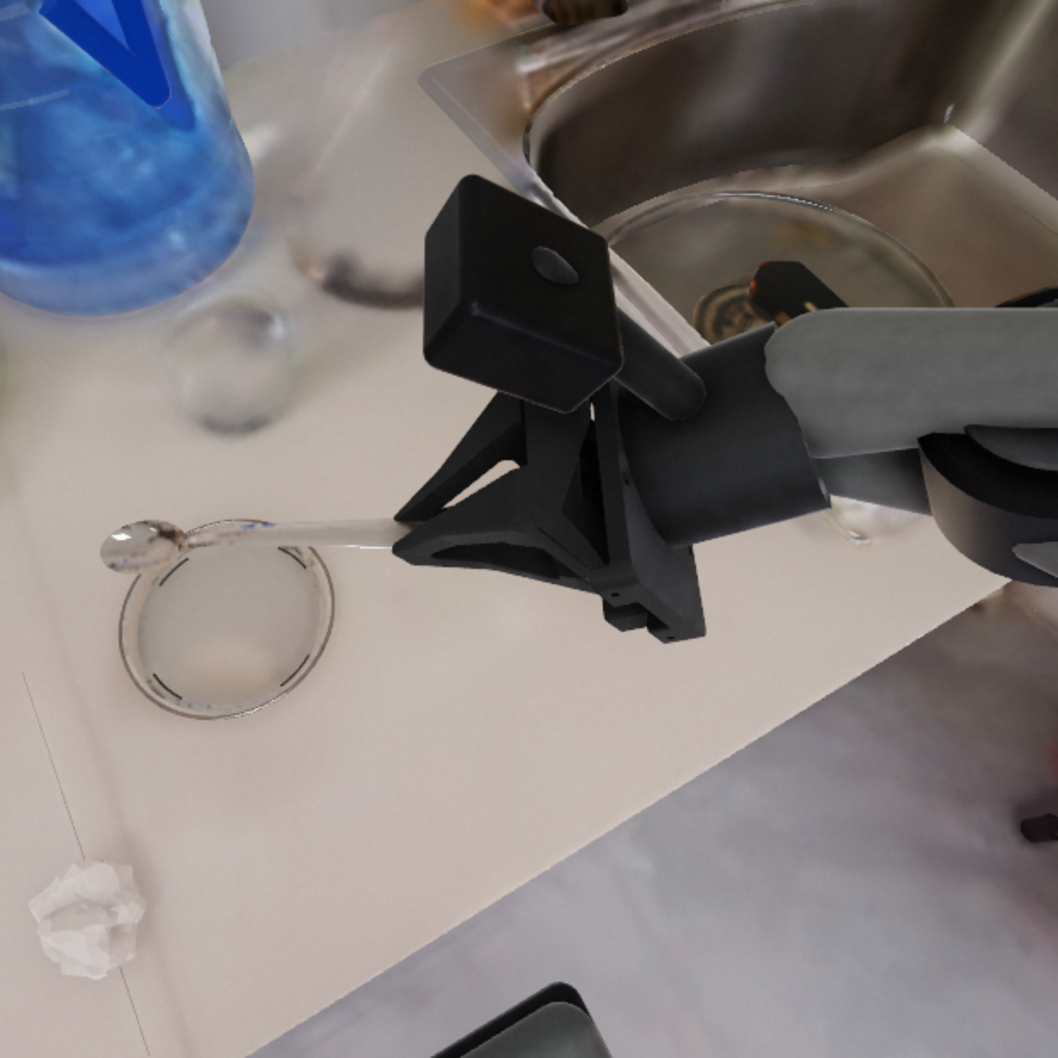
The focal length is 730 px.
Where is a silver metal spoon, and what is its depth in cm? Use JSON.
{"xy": [129, 554], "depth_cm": 29.9}
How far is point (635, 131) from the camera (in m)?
0.62
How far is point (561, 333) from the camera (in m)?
0.15
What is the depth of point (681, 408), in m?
0.20
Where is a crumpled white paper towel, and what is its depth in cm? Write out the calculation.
Position in the image: (92, 945)
Opposite edges: (70, 864), (111, 972)
Size in pixels = sqrt((111 - 70)^2 + (972 - 864)^2) = 116 px
Real size: about 4.2 cm
Distance = focal length * real size / size in pixels = 730 * 4.2 / 116 = 26.4 cm
